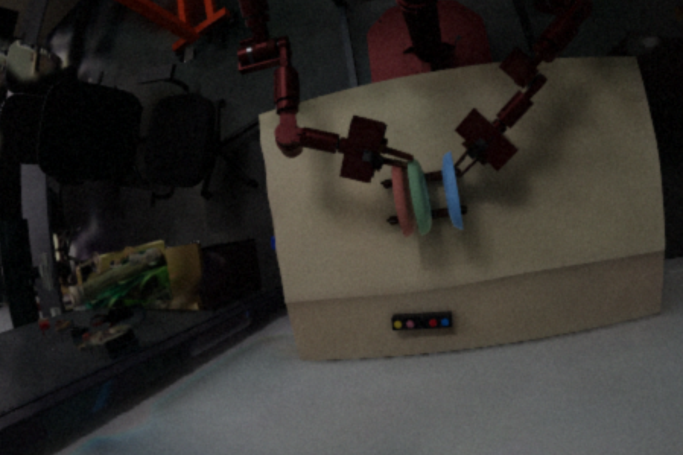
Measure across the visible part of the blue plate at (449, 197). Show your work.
True size ≈ 17.2 cm
Edge pixels: (445, 154), (457, 227)
Size in pixels = sqrt((457 - 445)^2 + (227 - 154)^2) = 74 px
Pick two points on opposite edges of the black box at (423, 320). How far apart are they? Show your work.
True size ≈ 17.2 cm
Edge pixels: (391, 322), (453, 319)
Size in pixels = sqrt((453 - 391)^2 + (322 - 319)^2) = 62 px
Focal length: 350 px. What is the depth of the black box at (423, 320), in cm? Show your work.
Distance = focal length * true size / size in pixels = 350 * 17.2 / 62 = 97.1 cm
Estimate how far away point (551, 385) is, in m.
0.654
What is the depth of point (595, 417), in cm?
49.3
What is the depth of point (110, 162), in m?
1.335
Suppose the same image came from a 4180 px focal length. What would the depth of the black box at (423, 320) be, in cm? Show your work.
Distance = focal length * true size / size in pixels = 4180 * 17.2 / 62 = 1159.6 cm
